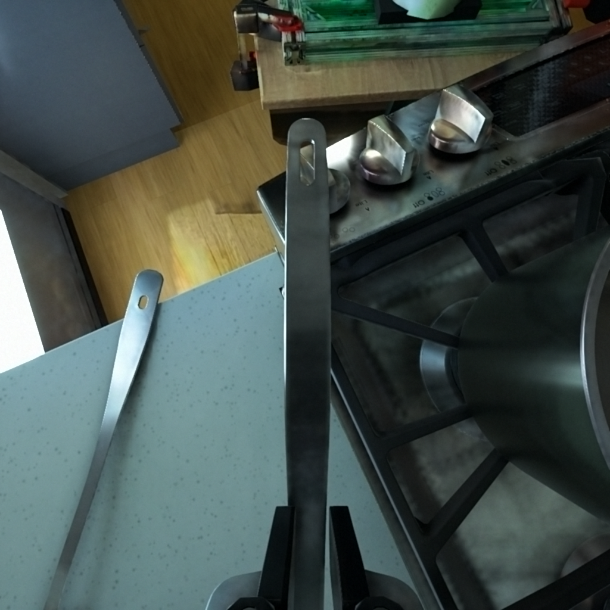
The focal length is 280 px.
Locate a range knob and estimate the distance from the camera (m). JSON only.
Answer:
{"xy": [399, 154], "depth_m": 0.220}

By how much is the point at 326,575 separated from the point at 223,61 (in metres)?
1.870

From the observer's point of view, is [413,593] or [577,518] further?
[577,518]

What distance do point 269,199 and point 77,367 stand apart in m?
0.227

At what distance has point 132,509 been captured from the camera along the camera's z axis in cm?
22.2

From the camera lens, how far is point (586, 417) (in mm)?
100

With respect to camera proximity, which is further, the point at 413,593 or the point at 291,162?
the point at 291,162

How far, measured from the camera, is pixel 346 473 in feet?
0.746

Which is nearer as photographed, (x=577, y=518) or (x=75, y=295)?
(x=577, y=518)

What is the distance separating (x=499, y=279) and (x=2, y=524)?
16.68 inches

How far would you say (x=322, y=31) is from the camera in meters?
0.476

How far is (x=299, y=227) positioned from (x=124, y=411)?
9.07 inches

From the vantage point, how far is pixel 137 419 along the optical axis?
233 mm

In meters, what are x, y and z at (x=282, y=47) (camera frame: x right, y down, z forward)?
(-0.041, -0.472, 0.505)

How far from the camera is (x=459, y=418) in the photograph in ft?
0.620

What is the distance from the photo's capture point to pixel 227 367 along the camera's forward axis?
0.790 ft

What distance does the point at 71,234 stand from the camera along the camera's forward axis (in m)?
1.167

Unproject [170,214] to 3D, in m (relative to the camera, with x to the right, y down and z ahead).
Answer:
(-0.599, -0.402, 1.226)
